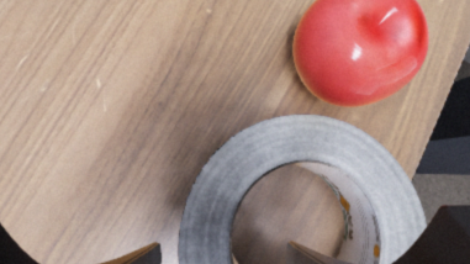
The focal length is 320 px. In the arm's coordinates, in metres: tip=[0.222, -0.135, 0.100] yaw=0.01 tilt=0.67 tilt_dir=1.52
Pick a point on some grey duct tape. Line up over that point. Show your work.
Grey duct tape: at (354, 177)
Where the gripper would land: (223, 243)
Gap right in the picture: about 0.070 m
Gap up in the picture: about 0.032 m
Picture right, in the arm's axes = (cos(yaw), sin(yaw)) = (cos(0.01), sin(0.01)) = (1.000, 0.010)
Picture up, in the arm's axes = (-sin(yaw), cos(yaw)) = (-0.010, 1.000)
Move = gap right * picture right + gap up * picture up = 0.070 * (1.000, 0.010) + 0.032 * (-0.010, 1.000) = (0.070, 0.033) m
New position = tip + move = (0.222, -0.135) + (0.070, 0.033) = (0.292, -0.102) m
Distance to move = sqrt(0.070^2 + 0.033^2) = 0.077 m
Lined up before moving (within 0.02 m)? 0.077 >= 0.02, so no
